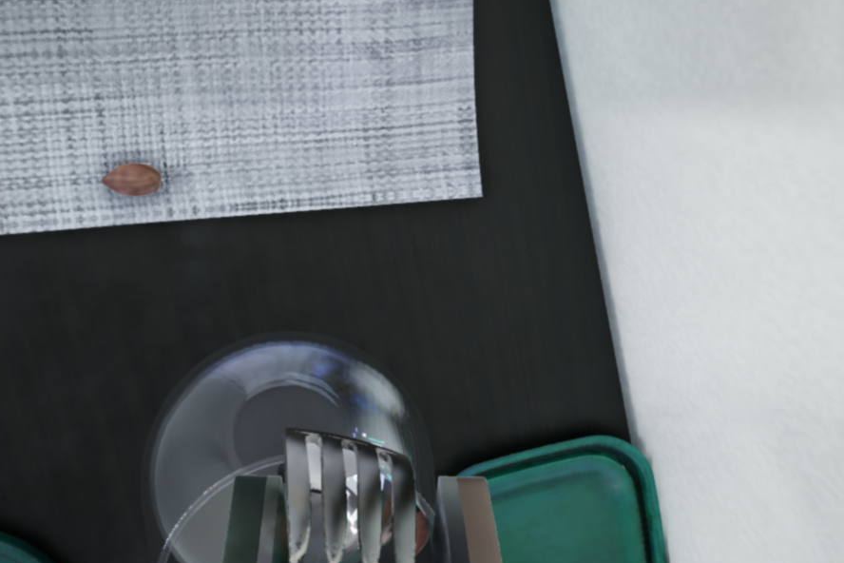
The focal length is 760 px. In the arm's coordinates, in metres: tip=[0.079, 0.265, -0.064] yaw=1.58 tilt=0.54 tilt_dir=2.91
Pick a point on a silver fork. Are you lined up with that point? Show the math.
Silver fork: at (316, 458)
Spot straight below the gripper: (343, 453)
Gap right in the picture ≈ -0.004 m
Gap up in the picture ≈ -0.003 m
Picture right, in the arm's axes = (cos(yaw), sin(yaw)) = (cos(1.58), sin(1.58)) = (-0.009, 1.000)
Picture up, in the arm's axes = (-sin(yaw), cos(yaw)) = (-1.000, -0.009)
Move = gap right * picture right + gap up * picture up = -0.004 * (-0.009, 1.000) + (-0.003) * (-1.000, -0.009) = (0.003, -0.004) m
Goal = tip + move = (0.079, 0.265) + (0.003, -0.004) = (0.082, 0.261) m
Distance to move = sqrt(0.003^2 + (-0.004)^2) = 0.005 m
Lined up (within 0.02 m)? 0.005 < 0.02, so yes
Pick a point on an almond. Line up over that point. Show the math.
Almond: at (127, 175)
Spot straight below the gripper: (343, 453)
Gap right in the picture ≈ -0.056 m
Gap up in the picture ≈ 0.053 m
Picture right, in the arm's axes = (cos(yaw), sin(yaw)) = (cos(1.58), sin(1.58)) = (-0.009, 1.000)
Picture up, in the arm's axes = (-sin(yaw), cos(yaw)) = (-1.000, -0.009)
Move = gap right * picture right + gap up * picture up = -0.056 * (-0.009, 1.000) + 0.053 * (-1.000, -0.009) = (-0.052, -0.056) m
Goal = tip + move = (0.079, 0.265) + (-0.052, -0.056) = (0.027, 0.209) m
Distance to move = sqrt((-0.052)^2 + (-0.056)^2) = 0.076 m
Lined up to begin with (within 0.02 m)? 0.076 >= 0.02, so no
